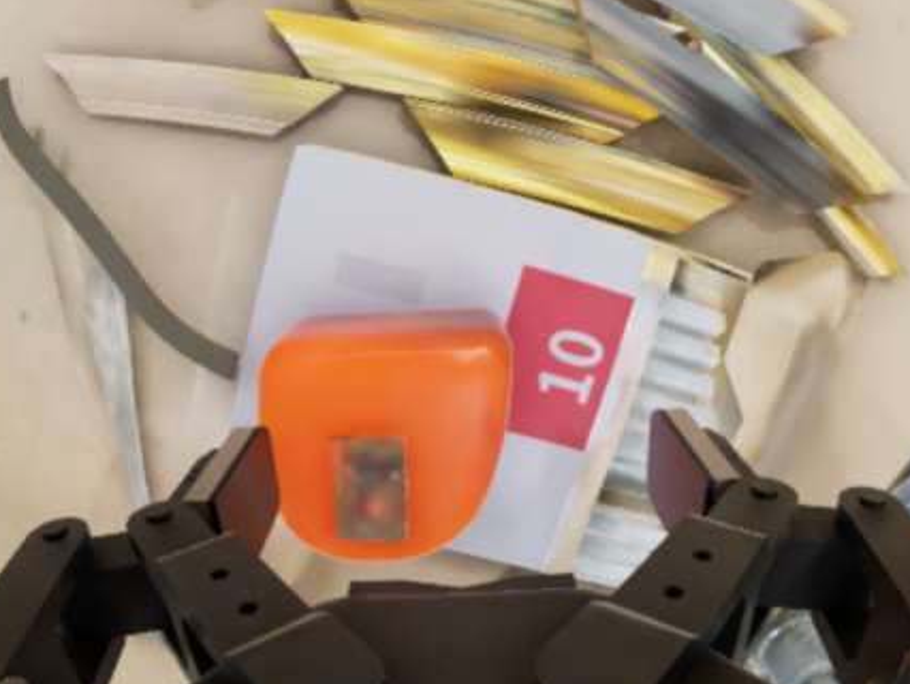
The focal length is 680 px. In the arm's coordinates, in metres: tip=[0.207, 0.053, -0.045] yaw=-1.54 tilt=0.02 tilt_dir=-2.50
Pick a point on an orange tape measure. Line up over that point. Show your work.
Orange tape measure: pixel (353, 407)
Spot straight below the gripper: (459, 409)
Error right in the image ≈ -0.027 m
Error up in the image ≈ 0.002 m
Image right, in the arm's axes = (cos(yaw), sin(yaw)) = (cos(-1.54), sin(-1.54)) = (0.031, -1.000)
Image up, in the arm's axes = (-sin(yaw), cos(yaw)) = (1.000, 0.031)
Move = error right × image right + error up × image up = -0.027 × (0.031, -1.000) + 0.002 × (1.000, 0.031) = (0.001, 0.027) m
Goal = tip + move = (0.207, 0.053) + (0.001, 0.027) = (0.208, 0.080) m
Distance to move = √(0.001² + 0.027²) = 0.027 m
Lined up to begin with (within 0.02 m)? 0.027 ≥ 0.02, so no
